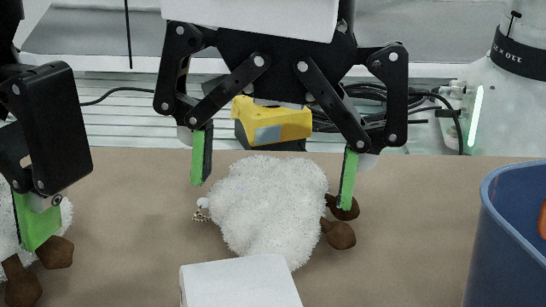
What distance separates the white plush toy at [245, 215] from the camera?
It's about 14.4 in away.
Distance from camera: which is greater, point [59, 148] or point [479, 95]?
Point [479, 95], by depth.
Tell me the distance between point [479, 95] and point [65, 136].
About 22.4 in.
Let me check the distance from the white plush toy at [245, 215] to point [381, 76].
Straight line: 4.4 in.
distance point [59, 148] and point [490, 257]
They're about 8.0 in apart.
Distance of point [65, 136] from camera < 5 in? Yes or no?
No
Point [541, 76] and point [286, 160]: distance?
About 15.8 in.
